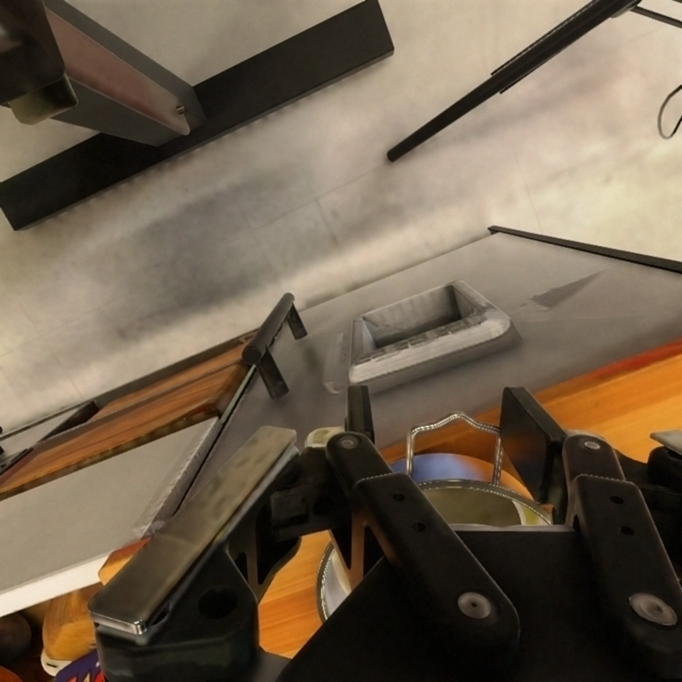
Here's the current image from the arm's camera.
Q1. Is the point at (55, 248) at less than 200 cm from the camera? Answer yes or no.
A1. yes

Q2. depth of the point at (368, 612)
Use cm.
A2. 7.6

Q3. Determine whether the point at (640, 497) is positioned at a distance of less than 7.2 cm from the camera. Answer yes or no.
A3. no

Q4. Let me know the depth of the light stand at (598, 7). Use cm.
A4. 42.0

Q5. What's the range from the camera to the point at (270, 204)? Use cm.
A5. 72.7

